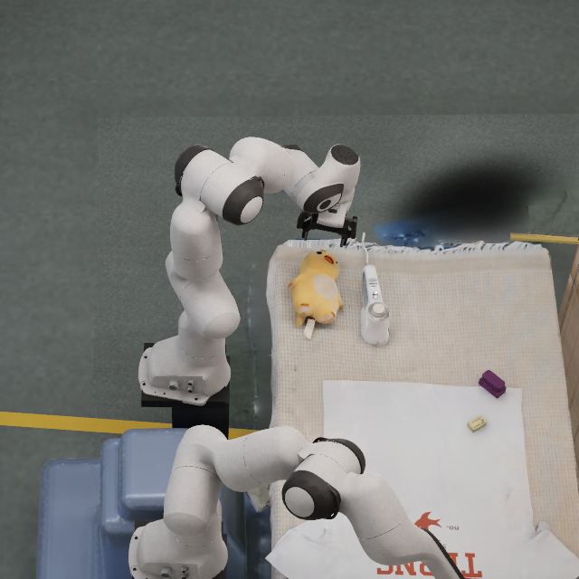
The distance from the camera to the white handheld steamer seen at column 374, row 327 is 4.40m.
The purple block seen at column 499, row 388 appears at a camera distance of 4.33m.
Pixel column 522, row 304 appears at a camera distance of 4.54m.
In this photo, of pixel column 301, row 393 and pixel column 177, row 508, the one closer to the camera is pixel column 177, row 508.
Measured in 3D, the distance from the yellow plush toy seen at column 317, row 275 to pixel column 301, row 393 is 0.31m.
